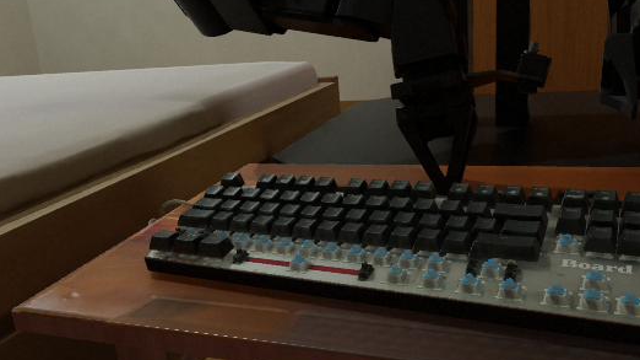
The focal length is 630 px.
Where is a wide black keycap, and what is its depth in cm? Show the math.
Pixel: (524, 252)
Opposite edges: (473, 244), (540, 250)
Size in pixels = √((540 - 473)² + (250 - 244)²) = 67 px
Physical size ≈ 4.2 cm
Depth = focal length · physical size / size in pixels = 630 · 4.2 / 67 = 39.5 cm
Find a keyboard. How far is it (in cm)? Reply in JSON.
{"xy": [624, 288], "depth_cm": 37.2}
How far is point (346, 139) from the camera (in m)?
1.07
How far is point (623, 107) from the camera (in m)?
0.53
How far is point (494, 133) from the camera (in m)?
1.02
